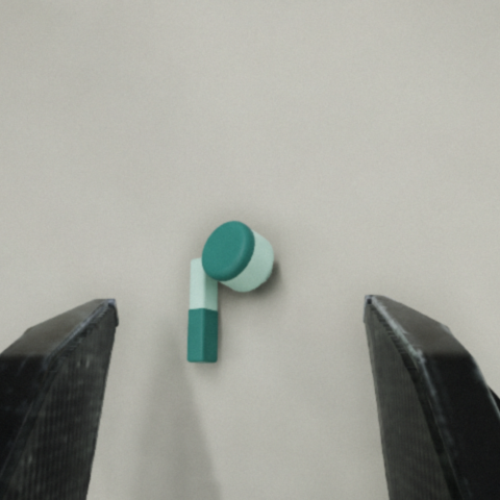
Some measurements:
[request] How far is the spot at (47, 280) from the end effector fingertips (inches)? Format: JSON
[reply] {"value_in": 2.1}
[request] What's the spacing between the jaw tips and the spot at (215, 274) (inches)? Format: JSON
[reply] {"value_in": 0.8}
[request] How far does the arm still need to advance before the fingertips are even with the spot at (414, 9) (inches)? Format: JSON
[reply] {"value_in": 3.2}
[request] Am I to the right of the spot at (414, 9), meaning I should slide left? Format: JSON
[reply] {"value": false}
